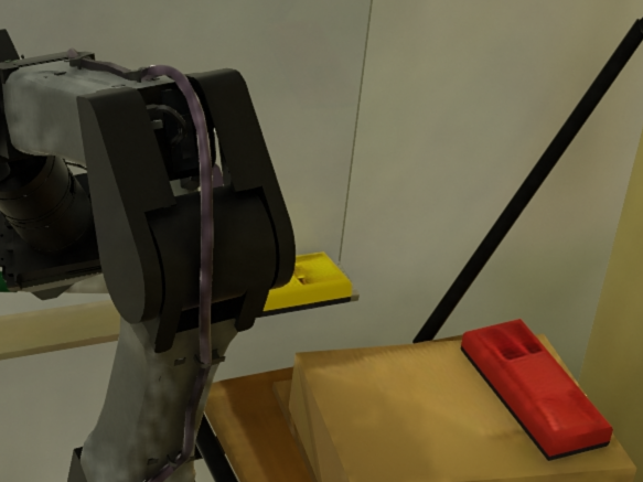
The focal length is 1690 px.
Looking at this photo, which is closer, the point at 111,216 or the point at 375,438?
the point at 111,216

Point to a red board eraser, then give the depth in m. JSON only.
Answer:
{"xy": [550, 407], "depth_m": 1.342}

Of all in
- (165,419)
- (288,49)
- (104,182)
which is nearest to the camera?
(104,182)

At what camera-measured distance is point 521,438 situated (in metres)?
1.344

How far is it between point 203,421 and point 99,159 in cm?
57.8

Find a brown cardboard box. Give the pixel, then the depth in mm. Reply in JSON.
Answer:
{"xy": [422, 406], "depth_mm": 1363}

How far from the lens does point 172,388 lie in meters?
0.978

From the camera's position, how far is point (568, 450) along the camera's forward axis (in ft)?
4.349

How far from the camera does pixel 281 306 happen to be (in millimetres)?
1492

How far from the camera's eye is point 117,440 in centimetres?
103.9

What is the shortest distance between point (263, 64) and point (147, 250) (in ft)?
1.821

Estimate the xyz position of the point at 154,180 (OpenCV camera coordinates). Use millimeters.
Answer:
(-88, -32, 896)

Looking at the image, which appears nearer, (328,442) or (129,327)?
(129,327)

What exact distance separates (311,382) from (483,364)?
0.468 ft

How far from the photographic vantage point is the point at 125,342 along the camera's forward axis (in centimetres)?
98.7

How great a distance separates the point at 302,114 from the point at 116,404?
1.623ft

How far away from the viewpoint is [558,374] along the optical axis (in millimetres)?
1376

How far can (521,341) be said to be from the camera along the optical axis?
4.611 feet

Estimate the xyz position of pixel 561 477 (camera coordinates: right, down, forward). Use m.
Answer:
(0.187, 0.184, 1.318)
